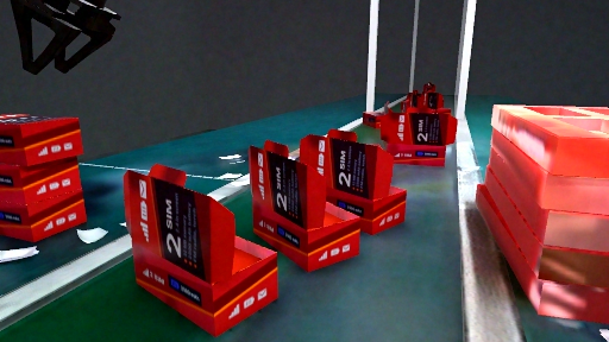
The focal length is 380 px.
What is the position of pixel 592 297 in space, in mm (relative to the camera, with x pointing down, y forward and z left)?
(114, 342, -258)

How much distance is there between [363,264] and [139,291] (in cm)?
25.8

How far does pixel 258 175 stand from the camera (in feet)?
1.71

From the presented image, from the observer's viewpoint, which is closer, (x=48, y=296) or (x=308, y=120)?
(x=48, y=296)

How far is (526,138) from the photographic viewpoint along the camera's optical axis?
1.341ft

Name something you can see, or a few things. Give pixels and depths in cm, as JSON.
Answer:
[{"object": "open red box", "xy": [408, 143], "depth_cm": 96.2}, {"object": "red tray", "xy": [528, 242], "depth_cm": 38.8}, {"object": "shut red box", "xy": [19, 225], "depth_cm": 51.2}]

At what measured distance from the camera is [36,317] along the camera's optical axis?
36.8 cm

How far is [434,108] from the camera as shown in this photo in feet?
6.16

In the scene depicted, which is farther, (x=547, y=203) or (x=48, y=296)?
(x=48, y=296)

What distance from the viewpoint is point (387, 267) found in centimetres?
46.3

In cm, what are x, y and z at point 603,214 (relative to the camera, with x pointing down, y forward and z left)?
(3.7, 32.7, -25.6)

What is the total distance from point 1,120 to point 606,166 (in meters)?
0.68

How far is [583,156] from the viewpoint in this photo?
0.31 m

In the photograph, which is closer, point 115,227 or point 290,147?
point 115,227

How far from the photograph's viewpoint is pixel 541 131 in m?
0.36

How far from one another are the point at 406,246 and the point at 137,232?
338 millimetres

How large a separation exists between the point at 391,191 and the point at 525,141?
23.1 cm

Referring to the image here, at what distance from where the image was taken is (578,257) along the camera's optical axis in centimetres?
34.0
